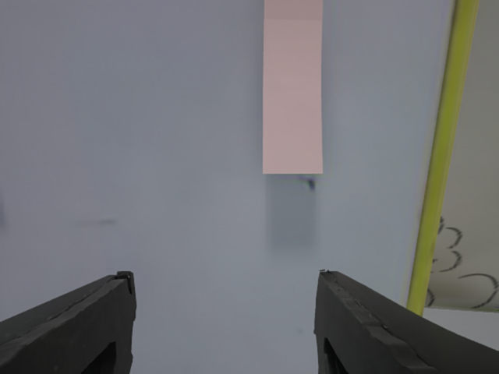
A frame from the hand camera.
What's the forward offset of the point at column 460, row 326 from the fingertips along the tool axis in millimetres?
Approximately 189 millimeters
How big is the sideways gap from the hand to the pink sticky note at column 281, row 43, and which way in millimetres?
Right by 16 millimeters
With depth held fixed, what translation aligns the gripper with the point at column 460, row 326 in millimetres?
Right by 179 millimeters, down by 179 millimeters
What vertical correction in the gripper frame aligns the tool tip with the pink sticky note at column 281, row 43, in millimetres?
Up by 46 millimeters
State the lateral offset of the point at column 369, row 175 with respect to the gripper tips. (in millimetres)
Right by 51 millimeters
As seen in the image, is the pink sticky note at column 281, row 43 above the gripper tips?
Yes
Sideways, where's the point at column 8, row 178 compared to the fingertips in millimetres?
Left by 95 millimeters
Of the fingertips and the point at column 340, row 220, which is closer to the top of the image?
The point at column 340, row 220
